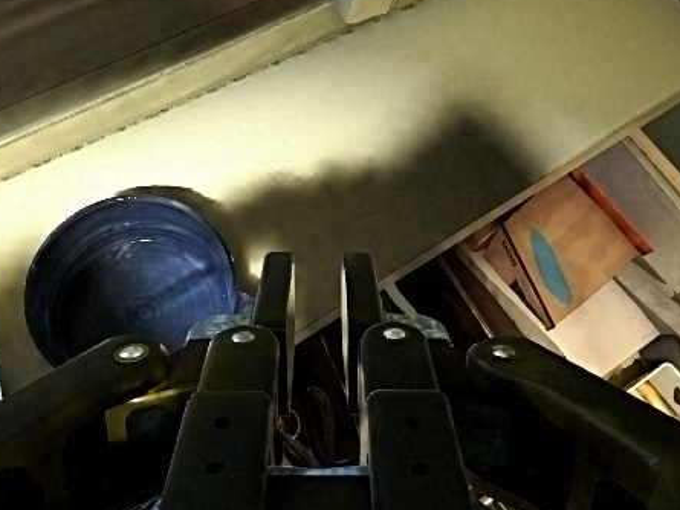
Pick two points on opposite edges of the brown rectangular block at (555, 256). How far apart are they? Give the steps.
Physical size ~ 10.5 cm
Opposite edges: (515, 292), (613, 206)
Size in the image = sqrt((613 - 515)**2 + (292 - 206)**2) = 130 px
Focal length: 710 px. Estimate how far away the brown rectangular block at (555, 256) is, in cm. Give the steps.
Depth = focal length * physical size / size in the image = 710 * 10.5 / 130 = 57.3 cm
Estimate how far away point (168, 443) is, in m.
0.123
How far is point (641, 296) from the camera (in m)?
0.606
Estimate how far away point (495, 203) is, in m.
0.460
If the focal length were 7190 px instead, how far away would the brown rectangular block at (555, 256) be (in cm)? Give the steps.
Depth = focal length * physical size / size in the image = 7190 * 10.5 / 130 = 580.7 cm
